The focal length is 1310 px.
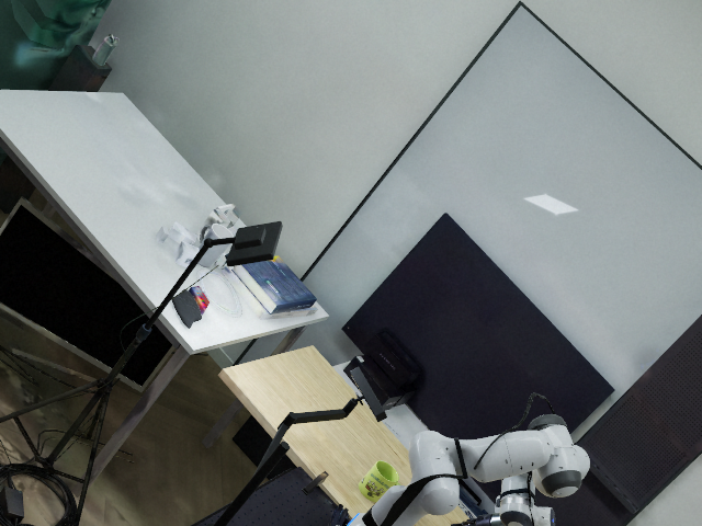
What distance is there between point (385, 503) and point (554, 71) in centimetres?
180.7

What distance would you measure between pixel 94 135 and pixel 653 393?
83.16 inches

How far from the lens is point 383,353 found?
15.529 ft

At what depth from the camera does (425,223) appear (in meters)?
4.782

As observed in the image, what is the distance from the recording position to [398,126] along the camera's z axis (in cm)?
481.5

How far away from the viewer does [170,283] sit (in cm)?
411.1

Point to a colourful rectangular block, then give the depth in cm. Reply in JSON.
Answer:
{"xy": [192, 302], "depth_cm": 406.2}

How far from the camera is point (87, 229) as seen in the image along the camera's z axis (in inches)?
159.92

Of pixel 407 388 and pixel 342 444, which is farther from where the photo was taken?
pixel 407 388

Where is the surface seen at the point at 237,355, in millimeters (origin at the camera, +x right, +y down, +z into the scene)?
(-457, 374, 5271)

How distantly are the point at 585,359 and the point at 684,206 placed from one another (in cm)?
62.8

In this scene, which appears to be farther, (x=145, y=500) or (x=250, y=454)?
(x=250, y=454)

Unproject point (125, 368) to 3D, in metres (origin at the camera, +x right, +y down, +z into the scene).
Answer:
(-0.830, 0.390, 4.813)

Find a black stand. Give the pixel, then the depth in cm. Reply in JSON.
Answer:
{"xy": [100, 396], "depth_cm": 404.2}

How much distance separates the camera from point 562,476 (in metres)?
3.314

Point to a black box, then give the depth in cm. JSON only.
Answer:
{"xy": [394, 368], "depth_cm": 471.8}

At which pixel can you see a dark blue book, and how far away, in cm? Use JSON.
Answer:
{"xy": [268, 281], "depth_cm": 434.5}

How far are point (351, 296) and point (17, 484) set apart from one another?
1475mm

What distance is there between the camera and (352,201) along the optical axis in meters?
4.941

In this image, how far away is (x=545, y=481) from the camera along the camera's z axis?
333.6cm

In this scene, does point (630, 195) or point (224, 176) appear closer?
point (630, 195)
